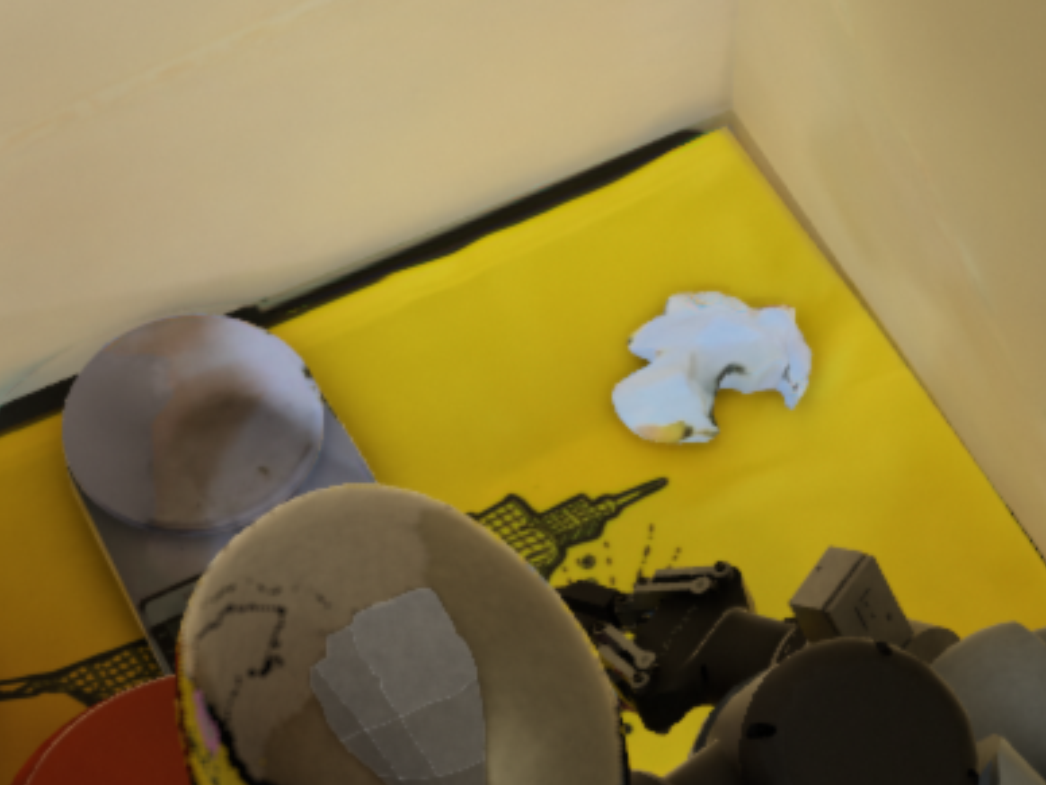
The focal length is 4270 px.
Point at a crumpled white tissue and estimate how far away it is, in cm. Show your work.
Pixel: (766, 343)
Endpoints: (647, 366), (811, 366)
Apparent span = 811 − 647 = 164 px
Actual span ≈ 9.4 cm
Depth = focal length × actual span / apparent span = 4270 × 9.4 / 164 = 244.7 cm
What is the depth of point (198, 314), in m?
2.47
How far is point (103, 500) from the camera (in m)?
2.40
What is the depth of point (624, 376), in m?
2.46
